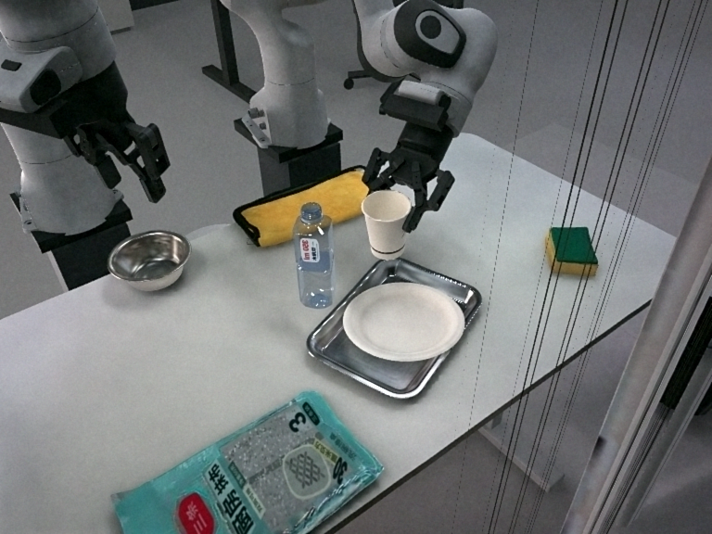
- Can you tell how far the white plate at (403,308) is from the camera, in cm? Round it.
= 96
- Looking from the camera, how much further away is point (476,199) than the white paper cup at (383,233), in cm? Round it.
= 29
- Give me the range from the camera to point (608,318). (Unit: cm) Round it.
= 94
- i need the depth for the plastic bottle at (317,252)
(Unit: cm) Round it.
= 89
